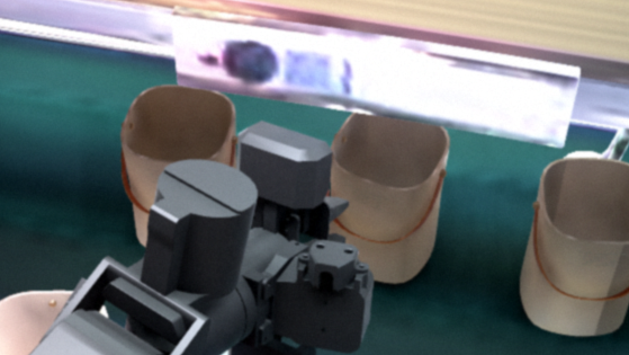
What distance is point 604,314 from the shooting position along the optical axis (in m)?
1.119

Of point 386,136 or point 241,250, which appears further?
point 386,136

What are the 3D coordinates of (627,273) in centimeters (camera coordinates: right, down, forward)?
(28.5, 8.7, 107.5)

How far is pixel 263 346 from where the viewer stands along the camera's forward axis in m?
0.805

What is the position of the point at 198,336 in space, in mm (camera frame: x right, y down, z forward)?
(-64, 88, 655)

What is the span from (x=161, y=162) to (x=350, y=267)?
16.47 inches

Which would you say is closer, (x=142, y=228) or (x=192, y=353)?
(x=192, y=353)

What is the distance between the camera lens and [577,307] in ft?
3.640

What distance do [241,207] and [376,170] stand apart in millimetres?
573

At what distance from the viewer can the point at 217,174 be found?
0.681m

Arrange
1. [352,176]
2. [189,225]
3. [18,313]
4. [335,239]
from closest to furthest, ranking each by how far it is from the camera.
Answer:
[189,225]
[335,239]
[18,313]
[352,176]

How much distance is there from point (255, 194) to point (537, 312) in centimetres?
54.1

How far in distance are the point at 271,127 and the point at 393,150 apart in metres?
0.439

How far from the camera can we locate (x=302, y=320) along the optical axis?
74.5 centimetres

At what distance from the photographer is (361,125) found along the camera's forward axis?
1.166 meters

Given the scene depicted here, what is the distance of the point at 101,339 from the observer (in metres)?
0.650

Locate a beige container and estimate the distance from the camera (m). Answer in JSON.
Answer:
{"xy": [610, 219], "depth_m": 1.158}

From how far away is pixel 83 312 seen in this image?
66.6 cm
